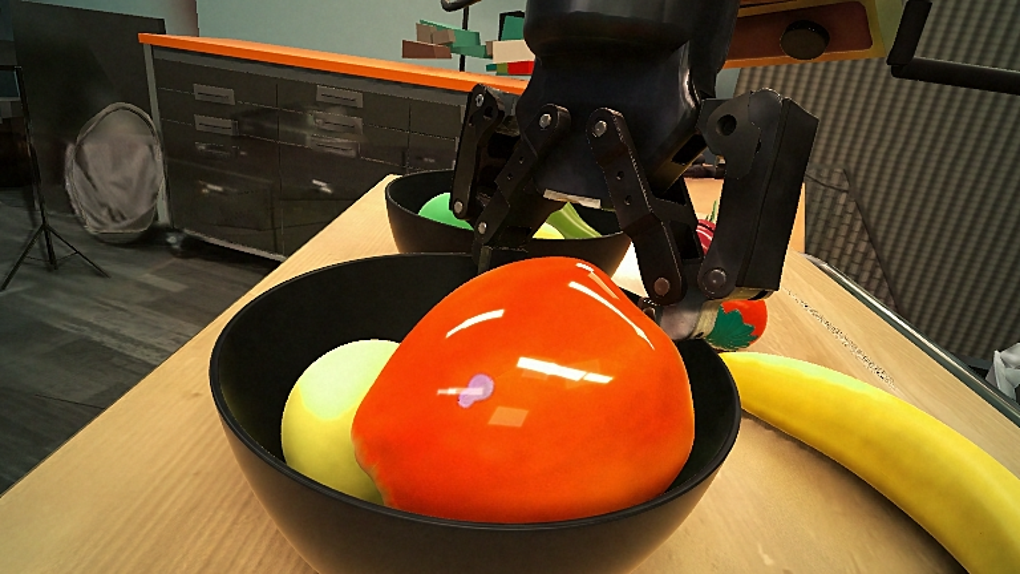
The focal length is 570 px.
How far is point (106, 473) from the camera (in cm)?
21.0
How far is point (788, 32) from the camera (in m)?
0.229
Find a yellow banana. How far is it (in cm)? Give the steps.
Location: (887, 455)
Edge pixels: (859, 476), (911, 405)
Apparent size = sqrt((911 - 859)^2 + (476 - 405)^2) = 88 px
Real size ≈ 3.7 cm
Distance from the camera = focal length * real size / apparent size = 570 * 3.7 / 88 = 24.0 cm
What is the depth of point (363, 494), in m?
0.176
